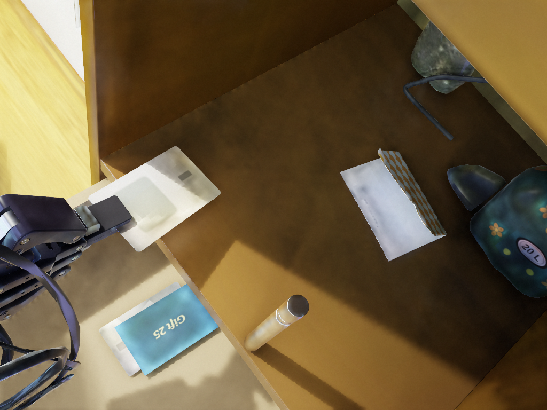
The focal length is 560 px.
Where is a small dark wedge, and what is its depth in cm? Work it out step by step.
Position in the image: (472, 195)
Edges: (463, 164), (488, 197)
Apparent size = sqrt((488 - 463)^2 + (197 - 164)^2) = 41 px
Actual size ≈ 3.9 cm
Distance = focal length * actual size / apparent size = 560 * 3.9 / 41 = 53.3 cm
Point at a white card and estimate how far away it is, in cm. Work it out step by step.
Position in the image: (174, 189)
Edges: (135, 168), (176, 225)
Apparent size = sqrt((176 - 135)^2 + (225 - 168)^2) = 70 px
Actual size ≈ 5.4 cm
Distance = focal length * actual size / apparent size = 560 * 5.4 / 70 = 43.2 cm
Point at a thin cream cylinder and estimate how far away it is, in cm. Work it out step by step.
Position in the image: (279, 322)
Edges: (269, 314), (282, 331)
Apparent size = sqrt((282 - 269)^2 + (331 - 314)^2) = 21 px
Actual size ≈ 1.3 cm
Distance = focal length * actual size / apparent size = 560 * 1.3 / 21 = 34.7 cm
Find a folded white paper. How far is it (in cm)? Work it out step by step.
Position in the image: (390, 200)
Edges: (370, 161), (417, 247)
Apparent size = sqrt((417 - 370)^2 + (247 - 161)^2) = 98 px
Actual size ≈ 9.2 cm
Distance = focal length * actual size / apparent size = 560 * 9.2 / 98 = 52.6 cm
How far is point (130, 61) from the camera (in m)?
0.38
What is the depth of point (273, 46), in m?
0.51
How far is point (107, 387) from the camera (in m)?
0.51
